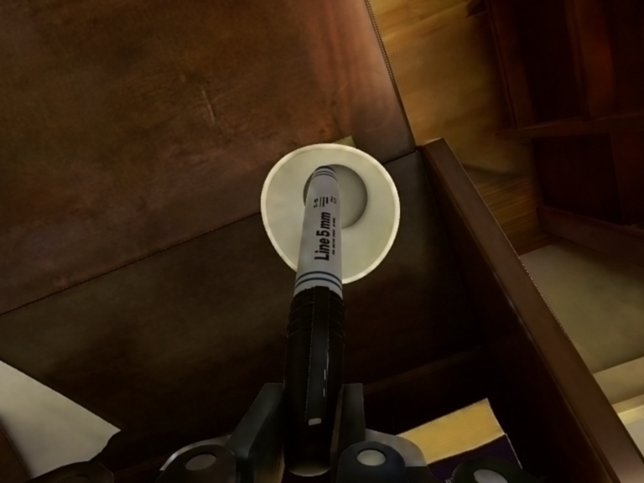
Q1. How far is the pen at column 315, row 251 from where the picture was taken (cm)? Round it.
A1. Approx. 13cm

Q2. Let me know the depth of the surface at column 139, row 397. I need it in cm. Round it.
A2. Approx. 40cm

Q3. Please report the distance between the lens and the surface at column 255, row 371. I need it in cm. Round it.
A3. Approx. 38cm

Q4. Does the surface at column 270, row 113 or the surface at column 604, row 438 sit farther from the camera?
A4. The surface at column 270, row 113

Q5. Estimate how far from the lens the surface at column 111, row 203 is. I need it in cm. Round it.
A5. Approx. 35cm

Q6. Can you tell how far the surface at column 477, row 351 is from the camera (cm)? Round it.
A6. Approx. 36cm

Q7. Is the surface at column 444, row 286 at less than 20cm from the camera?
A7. No

